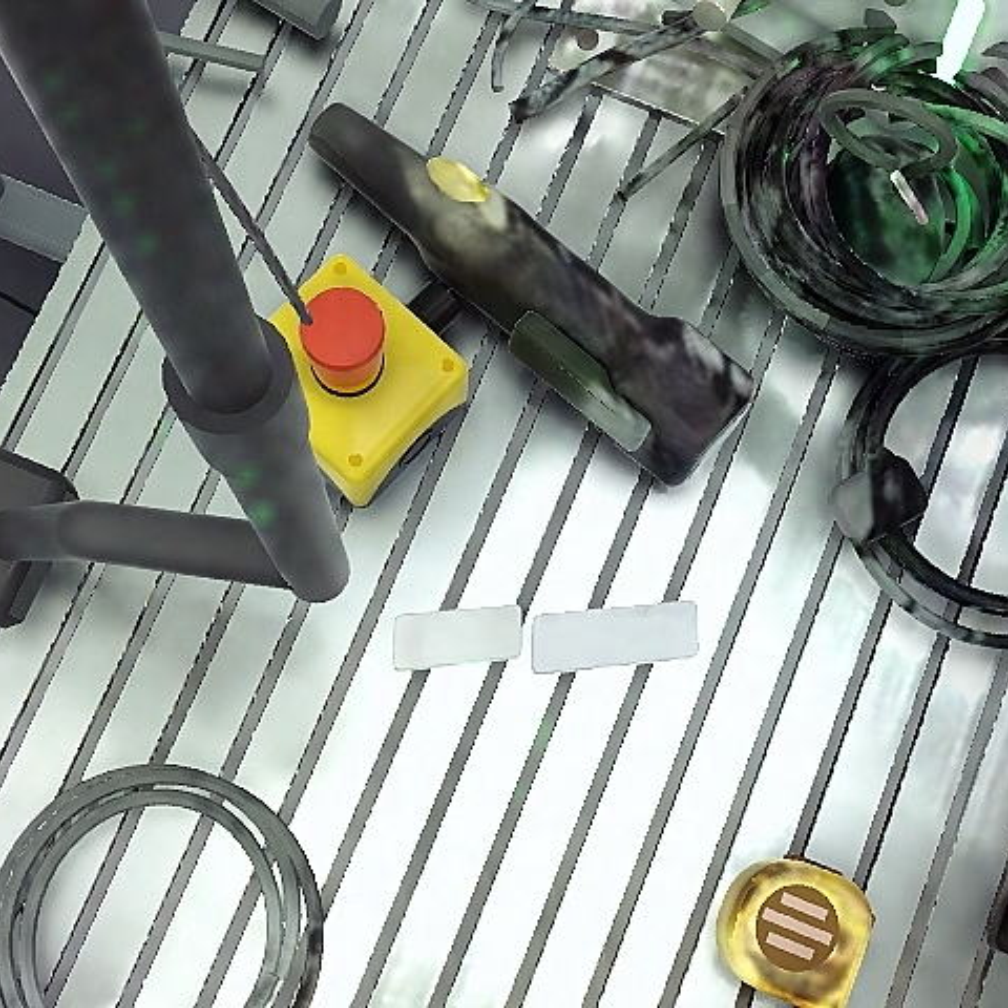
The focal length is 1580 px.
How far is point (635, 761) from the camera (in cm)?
68.8
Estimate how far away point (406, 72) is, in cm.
76.1
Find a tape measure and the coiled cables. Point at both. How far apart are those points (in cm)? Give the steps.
Tape measure: at (784, 950), depth ≈ 63.9 cm
Coiled cables: at (933, 339), depth ≈ 70.2 cm
Gap in the image plane ≈ 26.6 cm
Depth gap = 70.2 − 63.9 = 6.3 cm
Distance = √(gap in the image plane² + depth gap²) = √(26.6² + 6.3²) = 27.3 cm
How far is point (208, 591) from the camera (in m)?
0.70
